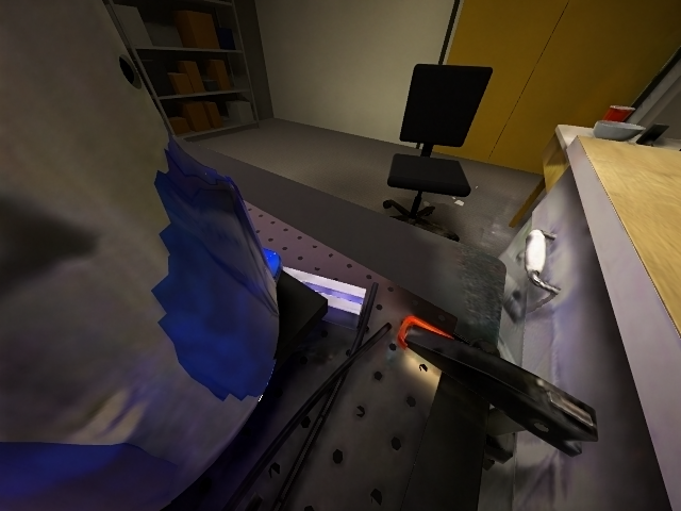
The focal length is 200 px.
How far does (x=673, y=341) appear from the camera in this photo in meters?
0.100

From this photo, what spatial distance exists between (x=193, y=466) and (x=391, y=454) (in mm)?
101

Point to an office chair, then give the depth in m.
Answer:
(450,100), 1.281 m

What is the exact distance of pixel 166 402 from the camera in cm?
6.6

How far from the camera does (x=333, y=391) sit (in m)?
0.135

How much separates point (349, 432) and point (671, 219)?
316 mm

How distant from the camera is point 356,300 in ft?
0.563

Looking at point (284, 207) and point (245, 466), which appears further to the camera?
point (284, 207)

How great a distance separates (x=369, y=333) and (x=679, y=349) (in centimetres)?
15.5

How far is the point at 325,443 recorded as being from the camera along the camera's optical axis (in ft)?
0.398

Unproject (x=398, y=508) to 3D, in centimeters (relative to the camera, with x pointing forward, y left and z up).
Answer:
(10.5, -3.0, -12.9)

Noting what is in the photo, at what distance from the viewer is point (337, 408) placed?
13.4 cm

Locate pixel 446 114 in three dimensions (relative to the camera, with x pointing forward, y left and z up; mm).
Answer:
(1331, -688, 916)

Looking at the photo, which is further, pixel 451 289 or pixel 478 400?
pixel 451 289

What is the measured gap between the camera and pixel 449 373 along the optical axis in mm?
140

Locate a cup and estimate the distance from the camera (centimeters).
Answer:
(623,113), 105.6 centimeters

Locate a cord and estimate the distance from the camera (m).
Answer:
(311, 443), 0.117 m

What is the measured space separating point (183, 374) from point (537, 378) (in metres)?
0.173

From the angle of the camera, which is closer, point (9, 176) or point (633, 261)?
point (9, 176)

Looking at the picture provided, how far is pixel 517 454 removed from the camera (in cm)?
18.2
